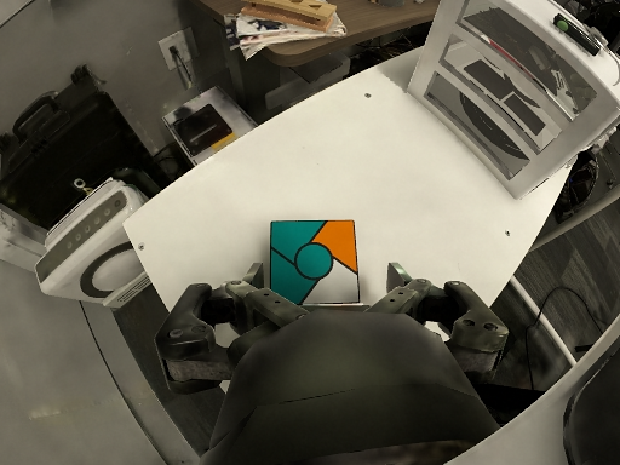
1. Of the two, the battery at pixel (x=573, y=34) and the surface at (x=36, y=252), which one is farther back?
surface at (x=36, y=252)
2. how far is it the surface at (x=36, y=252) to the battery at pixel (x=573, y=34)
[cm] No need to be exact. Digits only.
133
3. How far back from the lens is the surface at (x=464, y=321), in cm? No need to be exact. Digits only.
11
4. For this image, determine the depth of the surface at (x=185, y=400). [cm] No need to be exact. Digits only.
86
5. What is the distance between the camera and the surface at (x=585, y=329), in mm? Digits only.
957
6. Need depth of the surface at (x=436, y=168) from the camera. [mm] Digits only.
285
